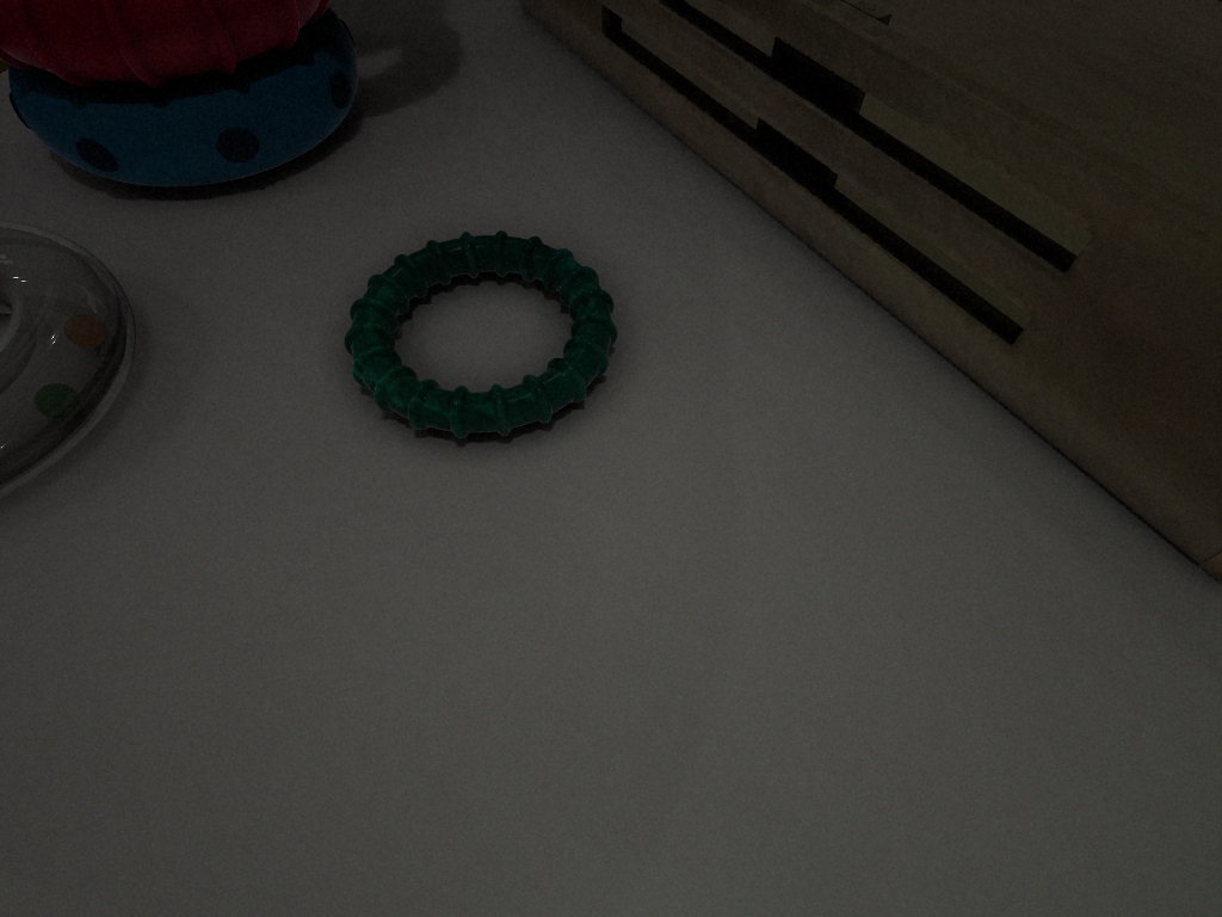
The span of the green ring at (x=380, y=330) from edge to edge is 2.4 inches.
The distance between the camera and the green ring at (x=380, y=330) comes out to 5.9 inches.
